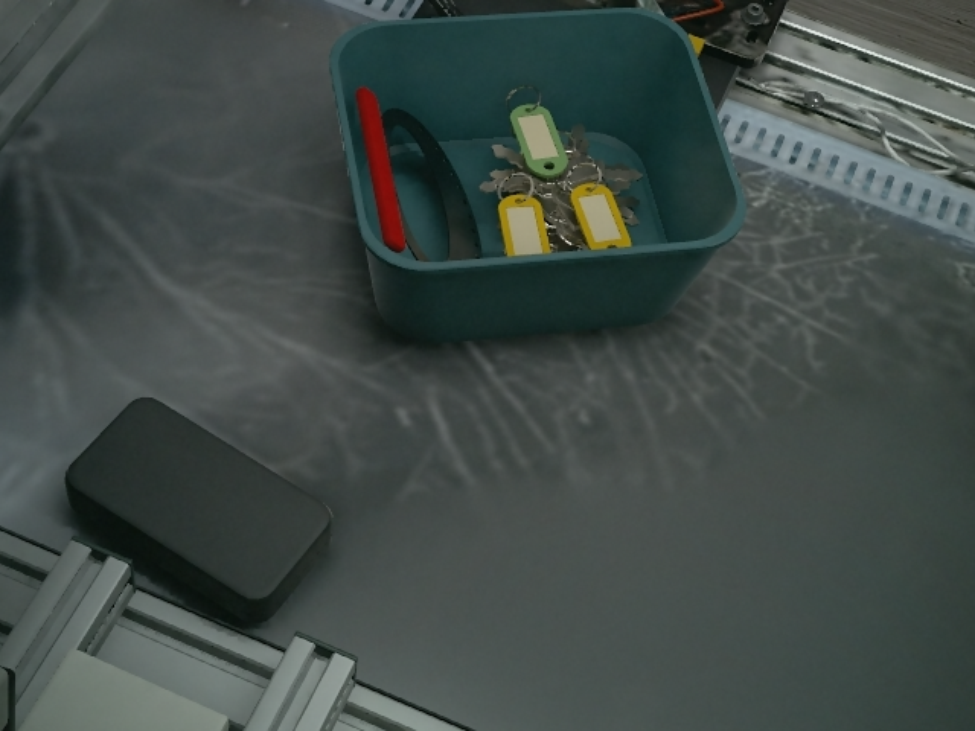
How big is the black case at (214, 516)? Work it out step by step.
Real span ≈ 11.8 cm
Endpoints: (94, 439), (305, 576)
Apparent span = √((305 − 94)² + (576 − 439)²) = 252 px
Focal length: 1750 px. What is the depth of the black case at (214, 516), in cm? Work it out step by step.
Depth = focal length × real span ÷ apparent span = 1750 × 11.8 ÷ 252 = 81.9 cm
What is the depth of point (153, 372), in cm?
86.6
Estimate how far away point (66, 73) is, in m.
0.97
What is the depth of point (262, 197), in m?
0.94
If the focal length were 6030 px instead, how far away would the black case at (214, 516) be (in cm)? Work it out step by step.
Depth = focal length × real span ÷ apparent span = 6030 × 11.8 ÷ 252 = 282.4 cm
